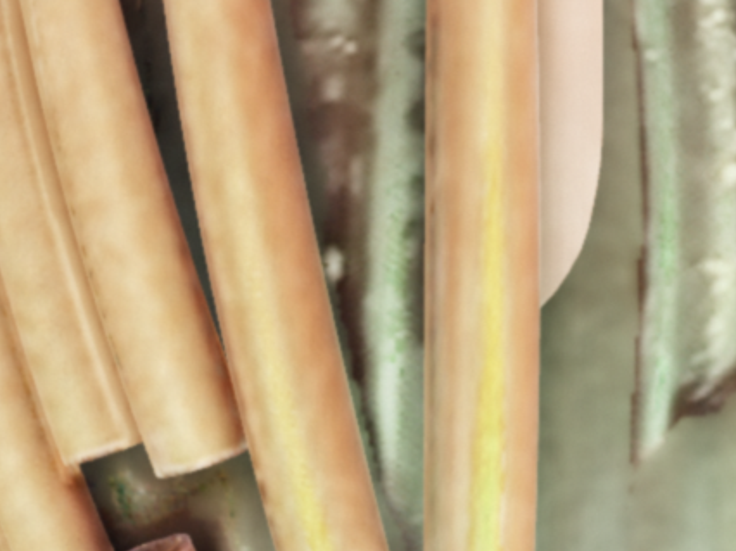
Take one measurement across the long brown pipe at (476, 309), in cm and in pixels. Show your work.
Real size ~ 1.9 cm
Edges: (425, 309), (540, 310)
Size in pixels = sqrt((540 - 425)**2 + (310 - 309)**2) = 115 px
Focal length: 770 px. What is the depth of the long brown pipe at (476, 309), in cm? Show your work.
Depth = focal length * real size / size in pixels = 770 * 1.9 / 115 = 12.7 cm
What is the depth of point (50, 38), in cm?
12.6
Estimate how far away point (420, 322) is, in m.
0.138
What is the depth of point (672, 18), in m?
0.142
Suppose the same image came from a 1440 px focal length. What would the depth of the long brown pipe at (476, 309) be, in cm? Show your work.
Depth = focal length * real size / size in pixels = 1440 * 1.9 / 115 = 23.8 cm
